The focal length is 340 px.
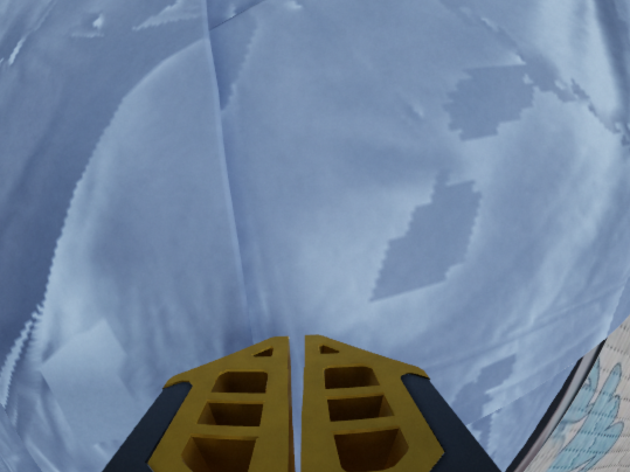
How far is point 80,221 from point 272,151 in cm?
6.8

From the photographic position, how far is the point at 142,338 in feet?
0.32

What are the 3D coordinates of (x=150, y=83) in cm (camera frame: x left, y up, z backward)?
(5.3, 4.9, -9.4)

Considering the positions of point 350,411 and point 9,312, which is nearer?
point 350,411

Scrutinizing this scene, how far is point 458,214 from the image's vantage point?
0.10 meters

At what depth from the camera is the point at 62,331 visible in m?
0.10

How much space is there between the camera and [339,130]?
102 millimetres

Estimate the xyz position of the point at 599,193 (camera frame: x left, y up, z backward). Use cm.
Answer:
(-10.9, 1.4, -10.0)

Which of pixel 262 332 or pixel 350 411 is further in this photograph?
pixel 262 332

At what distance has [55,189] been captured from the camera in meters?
0.09

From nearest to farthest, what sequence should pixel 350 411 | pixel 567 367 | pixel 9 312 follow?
pixel 350 411
pixel 9 312
pixel 567 367

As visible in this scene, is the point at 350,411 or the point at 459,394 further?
the point at 459,394

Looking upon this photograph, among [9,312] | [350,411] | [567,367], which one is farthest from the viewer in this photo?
[567,367]

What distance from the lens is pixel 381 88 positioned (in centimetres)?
10.2

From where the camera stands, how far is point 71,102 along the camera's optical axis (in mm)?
94

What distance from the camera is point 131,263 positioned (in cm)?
9.6

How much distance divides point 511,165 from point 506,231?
2.3 cm

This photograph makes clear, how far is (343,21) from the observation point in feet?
0.33

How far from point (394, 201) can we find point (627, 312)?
13.1cm

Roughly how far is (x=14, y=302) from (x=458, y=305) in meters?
0.16

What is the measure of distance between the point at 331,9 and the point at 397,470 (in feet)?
0.41

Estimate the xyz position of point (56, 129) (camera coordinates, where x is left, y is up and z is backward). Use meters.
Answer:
(0.092, 0.037, -0.094)

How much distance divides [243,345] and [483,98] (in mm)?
113
